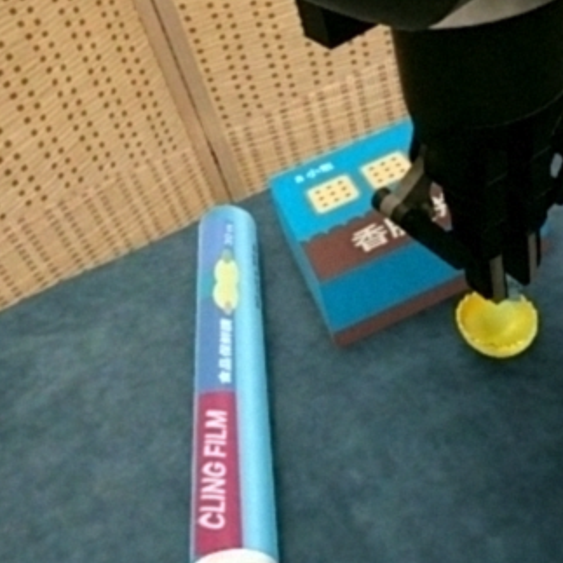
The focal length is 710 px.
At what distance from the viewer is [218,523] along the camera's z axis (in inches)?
13.73

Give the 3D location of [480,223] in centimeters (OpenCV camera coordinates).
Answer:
(9.7, -2.8, 34.5)

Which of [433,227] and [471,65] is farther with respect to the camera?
[433,227]

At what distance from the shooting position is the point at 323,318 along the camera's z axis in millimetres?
490

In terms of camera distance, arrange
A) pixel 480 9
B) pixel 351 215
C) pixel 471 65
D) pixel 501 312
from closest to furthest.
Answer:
pixel 480 9 → pixel 471 65 → pixel 501 312 → pixel 351 215

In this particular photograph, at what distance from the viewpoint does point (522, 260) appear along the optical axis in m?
0.385

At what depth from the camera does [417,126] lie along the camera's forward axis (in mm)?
315

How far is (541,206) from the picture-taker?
0.361 m

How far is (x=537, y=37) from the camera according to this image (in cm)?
26.8

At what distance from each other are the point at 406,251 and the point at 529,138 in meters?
0.140

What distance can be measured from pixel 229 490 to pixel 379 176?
0.253 meters

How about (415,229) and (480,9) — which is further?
(415,229)

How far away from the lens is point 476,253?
0.363 metres

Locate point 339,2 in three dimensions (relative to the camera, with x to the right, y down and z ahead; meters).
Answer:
(0.012, -0.058, 0.149)

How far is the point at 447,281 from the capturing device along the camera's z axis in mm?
470

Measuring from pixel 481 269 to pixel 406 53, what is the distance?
13.1cm

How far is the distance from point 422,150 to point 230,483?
19.1 cm
